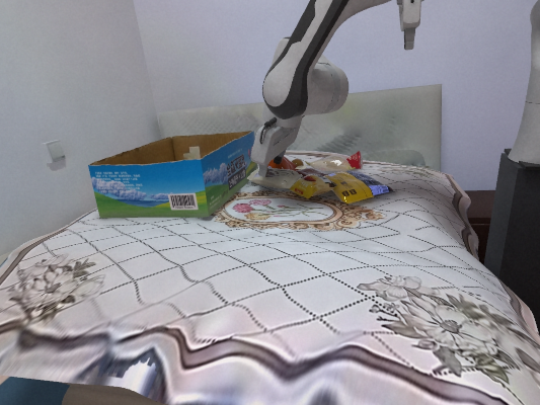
[INFO] the blue cardboard box at <183, 177> depth value (mm): 686
[INFO] the large yellow black packet at <352, 181> distance from the yellow edged snack bag at <335, 160> (mm): 144
[INFO] the yellow edged snack bag at <335, 160> z distance from camera (mm): 960
[INFO] the large yellow black packet at <352, 181> distance from viewpoint (mm): 831
[INFO] the spot at <314, 284> vs the spot at <215, 128> farther: spot at <215, 128>
